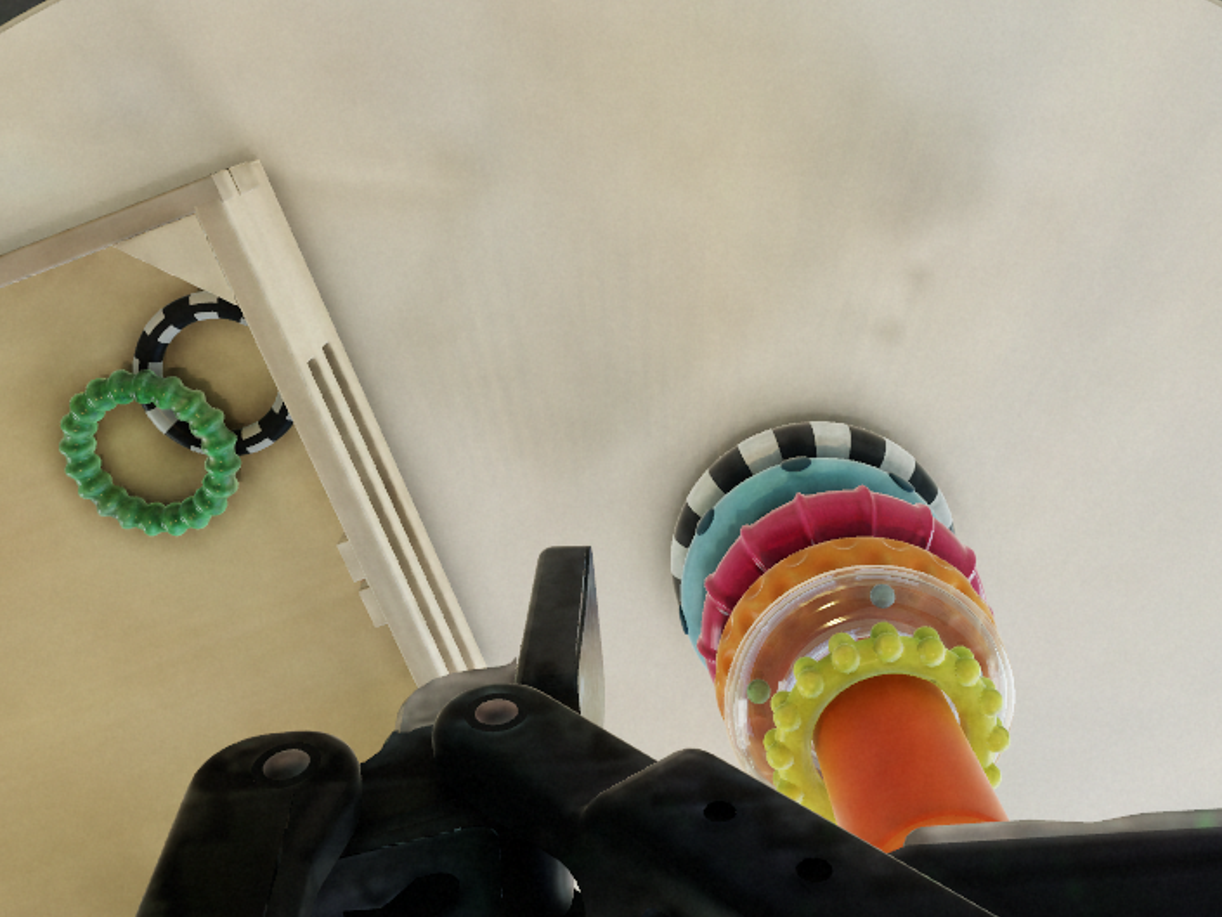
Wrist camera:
Is the green ring @ <169, 515> small enough across to fit a 13 cm opening? Reply YES or NO.
YES
For my depth test, please say which of the lime green ring @ <808, 786> and the green ring @ <169, 515> is the farther object.
the green ring
Give me the range from the camera to the clear ring @ <746, 715>. Round it.
roughly 33 cm
Distance of the lime green ring @ <808, 786> relative to the green ring @ <169, 515>? Round it.
roughly 24 cm
